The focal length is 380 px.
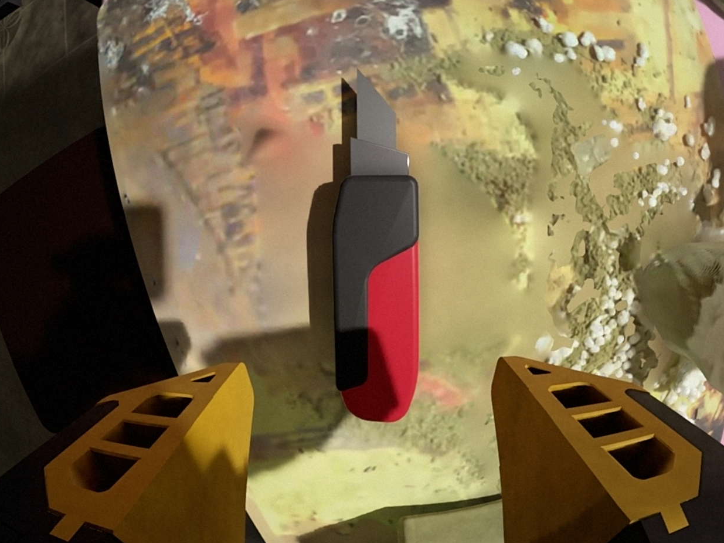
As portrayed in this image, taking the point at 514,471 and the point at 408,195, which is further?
the point at 408,195

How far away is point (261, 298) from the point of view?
0.156m

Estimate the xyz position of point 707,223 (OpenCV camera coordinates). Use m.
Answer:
(0.178, -0.025, 0.140)

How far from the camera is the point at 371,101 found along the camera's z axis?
13.0cm

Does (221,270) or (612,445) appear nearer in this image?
(612,445)

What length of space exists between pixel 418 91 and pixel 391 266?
69 mm

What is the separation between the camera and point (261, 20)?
0.132 metres

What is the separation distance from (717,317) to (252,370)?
0.204 metres

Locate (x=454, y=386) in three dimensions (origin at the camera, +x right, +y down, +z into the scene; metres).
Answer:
(0.041, 0.051, 0.162)

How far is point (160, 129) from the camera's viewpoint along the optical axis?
142 millimetres

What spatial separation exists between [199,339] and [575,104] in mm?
194

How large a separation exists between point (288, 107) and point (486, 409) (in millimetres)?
157

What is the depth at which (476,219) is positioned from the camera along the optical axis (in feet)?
0.480

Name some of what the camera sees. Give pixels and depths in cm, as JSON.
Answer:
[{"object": "red utility knife", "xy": [366, 298], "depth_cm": 13.7}]

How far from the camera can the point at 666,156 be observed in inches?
5.33

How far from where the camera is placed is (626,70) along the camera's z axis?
0.128 meters

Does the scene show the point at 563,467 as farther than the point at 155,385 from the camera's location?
No

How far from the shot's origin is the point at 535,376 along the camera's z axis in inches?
2.97
